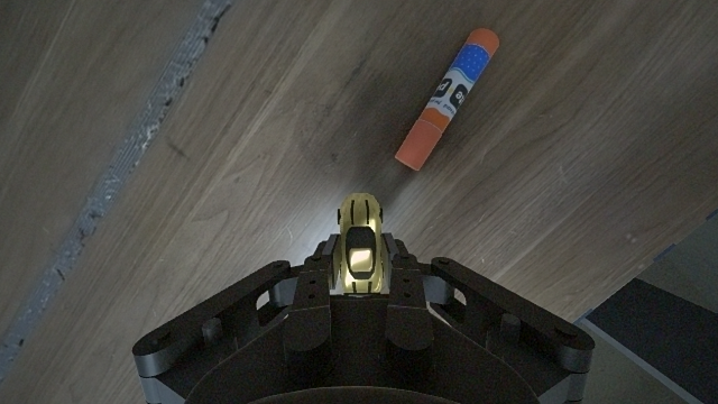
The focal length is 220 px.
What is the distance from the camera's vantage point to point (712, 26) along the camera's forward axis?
0.589 ft

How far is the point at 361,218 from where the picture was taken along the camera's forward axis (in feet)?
0.477

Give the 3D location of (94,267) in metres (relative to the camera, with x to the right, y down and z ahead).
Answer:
(-0.282, 0.070, 0.230)

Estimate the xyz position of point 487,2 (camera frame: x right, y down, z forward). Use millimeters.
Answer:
(106, -164, 177)

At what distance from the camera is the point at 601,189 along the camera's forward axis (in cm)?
20.9

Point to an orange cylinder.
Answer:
(429, 134)

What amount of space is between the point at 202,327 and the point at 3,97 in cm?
32.8

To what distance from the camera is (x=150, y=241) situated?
22.3cm

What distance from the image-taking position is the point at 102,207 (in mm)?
216

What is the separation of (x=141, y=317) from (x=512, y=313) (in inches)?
13.89

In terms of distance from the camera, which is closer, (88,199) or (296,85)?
(296,85)

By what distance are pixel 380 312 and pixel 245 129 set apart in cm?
19.9

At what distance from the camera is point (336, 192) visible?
8.31 inches

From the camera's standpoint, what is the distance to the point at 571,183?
0.681 ft

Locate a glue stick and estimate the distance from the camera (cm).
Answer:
(454, 77), 16.9 cm

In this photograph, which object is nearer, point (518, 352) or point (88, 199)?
point (518, 352)

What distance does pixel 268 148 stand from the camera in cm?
20.3

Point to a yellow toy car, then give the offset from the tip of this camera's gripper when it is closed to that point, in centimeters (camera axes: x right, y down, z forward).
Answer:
[357,237], offset (-0.3, -1.0, -0.8)

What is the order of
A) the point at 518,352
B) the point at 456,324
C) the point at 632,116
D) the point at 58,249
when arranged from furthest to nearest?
1. the point at 58,249
2. the point at 632,116
3. the point at 456,324
4. the point at 518,352

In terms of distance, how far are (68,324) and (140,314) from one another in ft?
0.283
